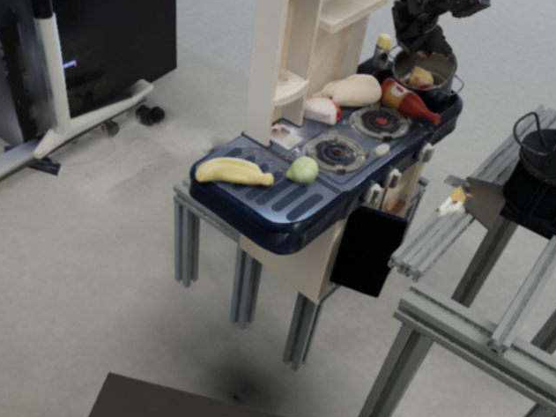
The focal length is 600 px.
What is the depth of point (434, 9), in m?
0.694
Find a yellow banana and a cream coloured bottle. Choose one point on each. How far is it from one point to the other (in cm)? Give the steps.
Yellow banana: pixel (253, 175), depth ≈ 77.5 cm
Cream coloured bottle: pixel (357, 93), depth ≈ 89.3 cm
Gap across the image ≈ 21.5 cm
Depth gap = 89.3 − 77.5 = 11.8 cm
Straight-line distance = √(gap across the image² + depth gap²) = √(21.5² + 11.8²) = 24.5 cm
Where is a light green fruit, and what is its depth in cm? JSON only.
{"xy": [307, 167], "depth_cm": 77.8}
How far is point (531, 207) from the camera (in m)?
0.740
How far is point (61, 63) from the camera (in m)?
1.451
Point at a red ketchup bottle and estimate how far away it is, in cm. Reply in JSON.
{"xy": [391, 99], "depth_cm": 90.4}
